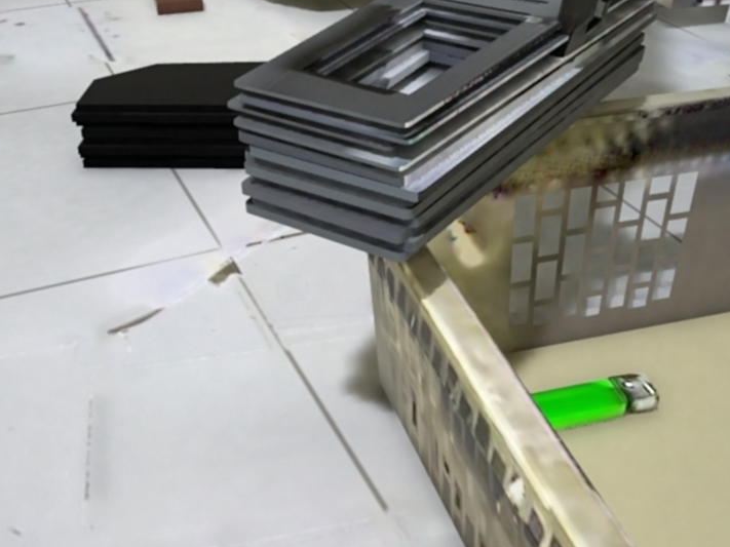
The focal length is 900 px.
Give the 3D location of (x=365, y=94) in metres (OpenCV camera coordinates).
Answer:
(0.000, -0.059, 0.302)

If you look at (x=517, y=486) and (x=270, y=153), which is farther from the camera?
(x=270, y=153)

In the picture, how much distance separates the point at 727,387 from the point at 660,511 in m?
0.11

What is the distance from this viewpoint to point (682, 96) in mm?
499

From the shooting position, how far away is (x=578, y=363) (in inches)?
20.87

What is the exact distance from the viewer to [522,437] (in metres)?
0.28

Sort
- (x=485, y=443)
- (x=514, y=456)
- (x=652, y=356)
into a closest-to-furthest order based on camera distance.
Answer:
(x=514, y=456), (x=485, y=443), (x=652, y=356)

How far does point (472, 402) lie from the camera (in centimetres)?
30.6

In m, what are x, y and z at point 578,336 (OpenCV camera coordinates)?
(0.128, 0.038, 0.548)

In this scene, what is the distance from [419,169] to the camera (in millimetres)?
296

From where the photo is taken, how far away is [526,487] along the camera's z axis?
274 millimetres

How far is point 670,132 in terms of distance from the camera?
500 millimetres

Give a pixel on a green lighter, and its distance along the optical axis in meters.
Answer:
(570, 414), 0.477 meters

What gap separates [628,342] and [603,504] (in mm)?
304

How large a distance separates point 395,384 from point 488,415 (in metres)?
0.19

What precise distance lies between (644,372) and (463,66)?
272 millimetres

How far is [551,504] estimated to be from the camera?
26.0 centimetres

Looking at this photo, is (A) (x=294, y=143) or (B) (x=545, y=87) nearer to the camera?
(A) (x=294, y=143)
